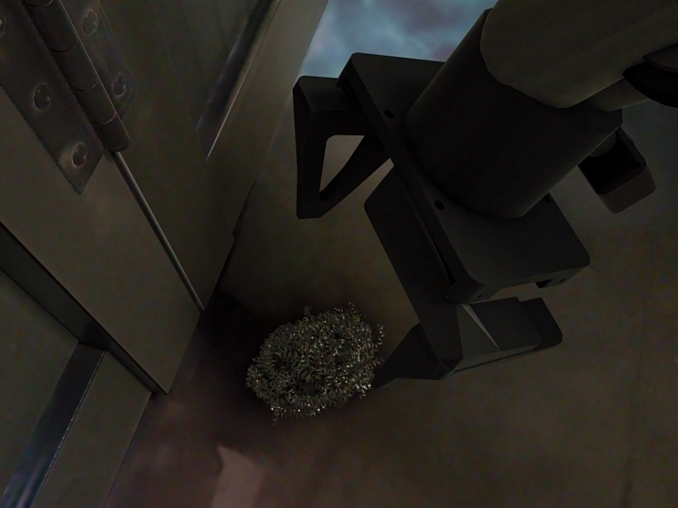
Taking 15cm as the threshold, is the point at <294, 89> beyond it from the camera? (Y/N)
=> Y.
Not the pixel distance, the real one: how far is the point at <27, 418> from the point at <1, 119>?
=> Roughly 13.9cm.
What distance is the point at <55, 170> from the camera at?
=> Roughly 20.4cm.
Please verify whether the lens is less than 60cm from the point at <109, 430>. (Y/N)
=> Y.
